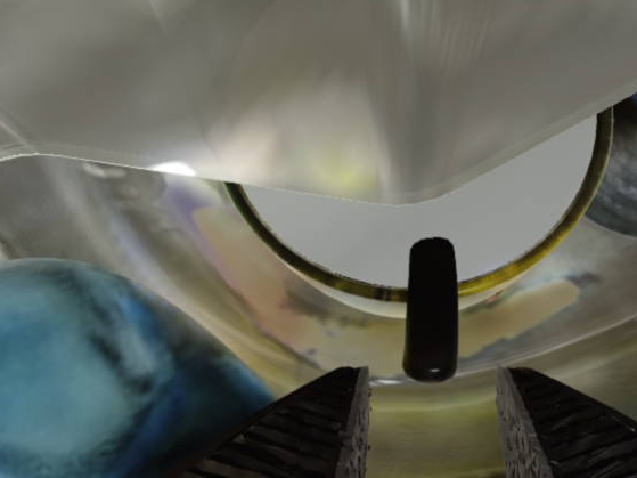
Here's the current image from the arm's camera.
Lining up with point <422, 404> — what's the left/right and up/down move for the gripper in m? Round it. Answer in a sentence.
Lining up the fingers on point <422, 404> means moving them 0.00 m to the left and 0.05 m down.
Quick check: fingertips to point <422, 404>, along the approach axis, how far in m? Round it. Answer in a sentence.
Looking down the gripper's axis, the fingertips are behind point <422, 404> by 0.06 m.
